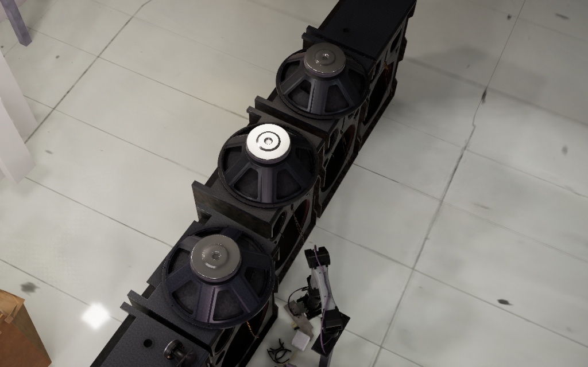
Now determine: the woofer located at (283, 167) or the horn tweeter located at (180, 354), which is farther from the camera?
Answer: the woofer
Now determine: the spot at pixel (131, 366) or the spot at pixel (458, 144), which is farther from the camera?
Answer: the spot at pixel (458, 144)
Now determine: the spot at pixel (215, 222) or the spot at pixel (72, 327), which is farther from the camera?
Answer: the spot at pixel (72, 327)
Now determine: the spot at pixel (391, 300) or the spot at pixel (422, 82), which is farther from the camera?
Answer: the spot at pixel (422, 82)
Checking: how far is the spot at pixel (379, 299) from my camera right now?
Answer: 11.9 ft
